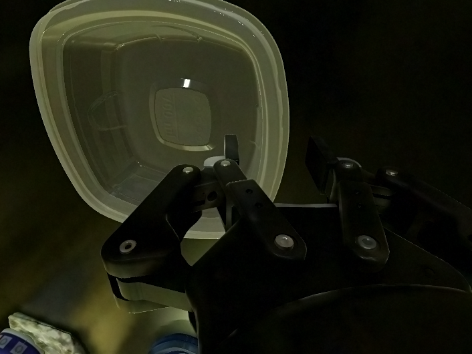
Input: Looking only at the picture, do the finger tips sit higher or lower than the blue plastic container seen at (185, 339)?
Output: The finger tips are higher in the picture.
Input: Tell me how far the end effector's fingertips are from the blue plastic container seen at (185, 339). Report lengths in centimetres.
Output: Something like 37.3 cm.
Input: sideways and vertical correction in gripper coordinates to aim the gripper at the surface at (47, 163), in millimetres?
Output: You'd move 234 mm left and 67 mm down.
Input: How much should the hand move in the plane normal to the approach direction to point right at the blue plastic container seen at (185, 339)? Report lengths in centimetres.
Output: Shift 9.5 cm left and 35.7 cm down.
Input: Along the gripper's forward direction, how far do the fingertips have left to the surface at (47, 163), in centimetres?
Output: Approximately 10.0 cm.
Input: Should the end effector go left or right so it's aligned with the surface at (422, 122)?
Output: right
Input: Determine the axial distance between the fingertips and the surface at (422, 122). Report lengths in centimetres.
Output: 1.3 cm.
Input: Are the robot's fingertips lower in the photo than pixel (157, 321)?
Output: No.
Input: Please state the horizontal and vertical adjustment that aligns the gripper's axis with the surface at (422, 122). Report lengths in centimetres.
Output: Shift 10.9 cm right and 1.2 cm up.
